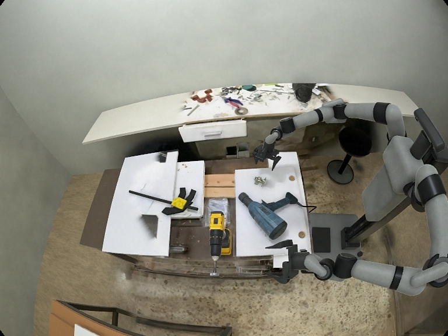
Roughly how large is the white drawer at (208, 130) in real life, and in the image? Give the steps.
Real size ≈ 42.1 cm
Edges: (180, 133), (247, 127)
Size in the image = √((247 - 180)² + (133 - 127)²) = 67 px
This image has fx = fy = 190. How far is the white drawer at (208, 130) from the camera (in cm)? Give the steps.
Depth = focal length · real size / size in the image = 190 · 42.1 / 67 = 119.4 cm
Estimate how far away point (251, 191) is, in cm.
97.8
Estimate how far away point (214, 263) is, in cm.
61.8
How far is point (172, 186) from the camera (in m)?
1.01
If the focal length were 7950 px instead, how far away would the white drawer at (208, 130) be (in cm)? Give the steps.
Depth = focal length · real size / size in the image = 7950 · 42.1 / 67 = 4995.4 cm
